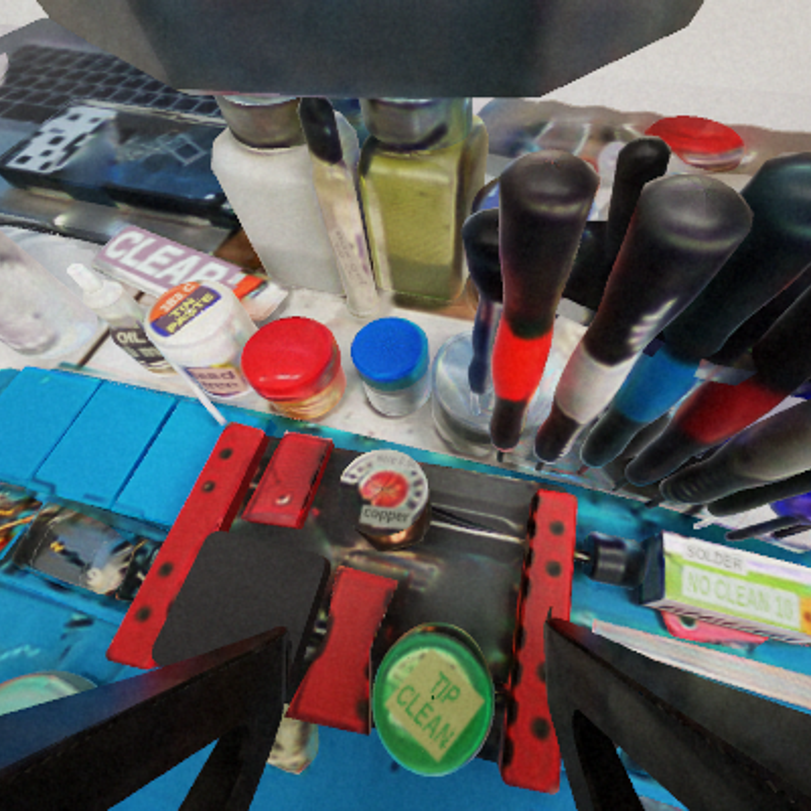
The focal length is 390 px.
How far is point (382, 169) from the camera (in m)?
0.157
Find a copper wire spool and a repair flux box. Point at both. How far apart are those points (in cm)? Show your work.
Copper wire spool: at (400, 520), depth ≈ 11.2 cm
Repair flux box: at (704, 597), depth ≈ 11.9 cm
Gap in the image plane ≈ 9.5 cm
Depth gap = 11.9 - 11.2 = 0.7 cm
Straight-line distance = √(gap in the image plane² + depth gap²) = √(9.5² + 0.7²) = 9.5 cm
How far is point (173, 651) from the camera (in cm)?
11.4
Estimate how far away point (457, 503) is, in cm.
13.9
